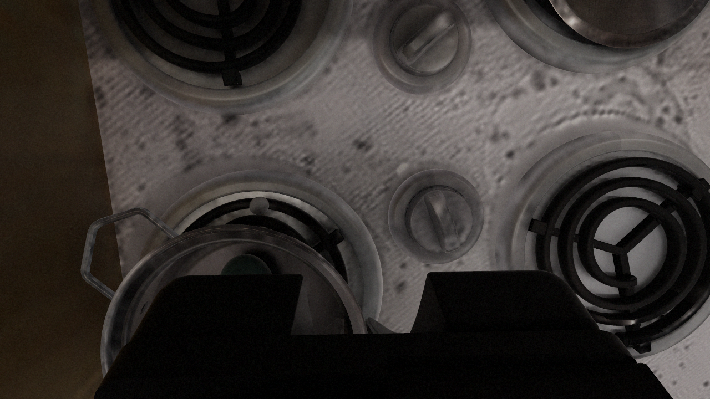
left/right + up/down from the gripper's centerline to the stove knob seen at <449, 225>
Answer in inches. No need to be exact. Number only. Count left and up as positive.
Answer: -2, +1
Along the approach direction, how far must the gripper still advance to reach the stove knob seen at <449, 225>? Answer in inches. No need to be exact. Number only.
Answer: 2
